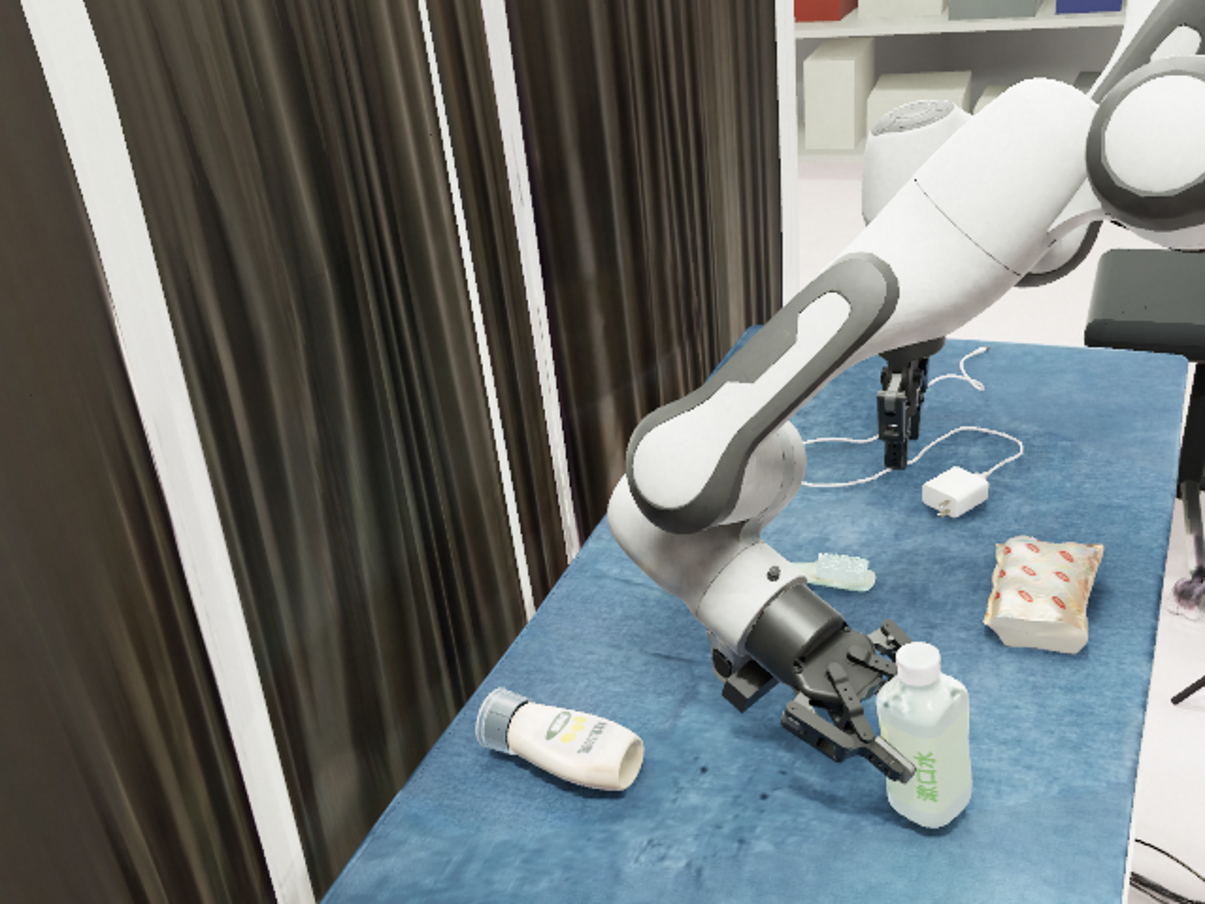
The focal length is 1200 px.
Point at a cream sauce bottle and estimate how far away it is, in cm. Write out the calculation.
Pixel: (577, 759)
Edges: (507, 723), (640, 768)
Size in pixels = √((640 − 507)² + (768 − 723)²) = 140 px
Real size ≈ 12.4 cm
Depth = focal length × real size ÷ size in pixels = 1200 × 12.4 ÷ 140 = 106.3 cm
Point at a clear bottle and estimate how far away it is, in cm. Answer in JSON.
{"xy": [934, 797], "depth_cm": 93.5}
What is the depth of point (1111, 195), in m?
0.746
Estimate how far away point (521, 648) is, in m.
1.233
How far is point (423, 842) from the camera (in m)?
1.033
